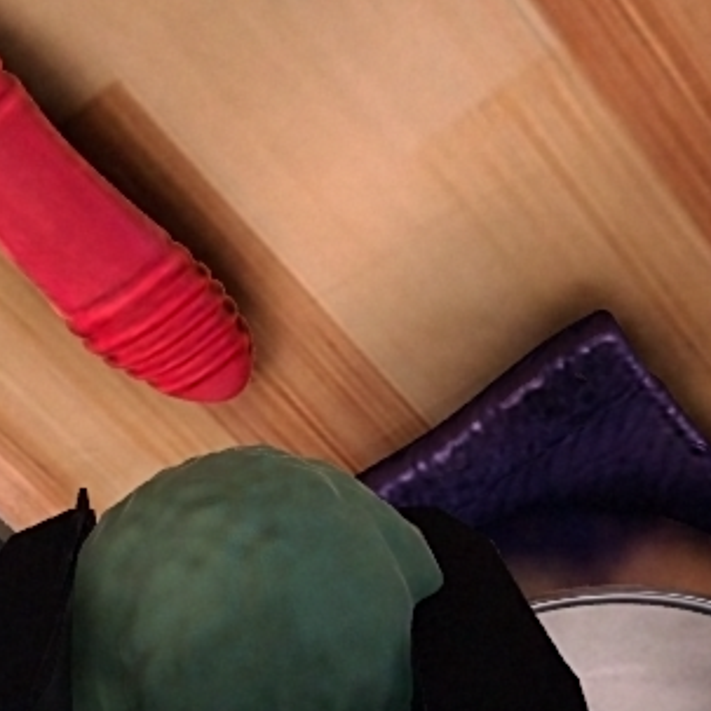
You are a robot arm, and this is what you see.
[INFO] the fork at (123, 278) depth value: 0.189 metres
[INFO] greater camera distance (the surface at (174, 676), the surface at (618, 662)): The surface at (618, 662)
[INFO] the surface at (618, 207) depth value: 0.202 metres
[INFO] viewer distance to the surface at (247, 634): 0.126 metres
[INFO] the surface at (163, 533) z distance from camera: 0.135 metres
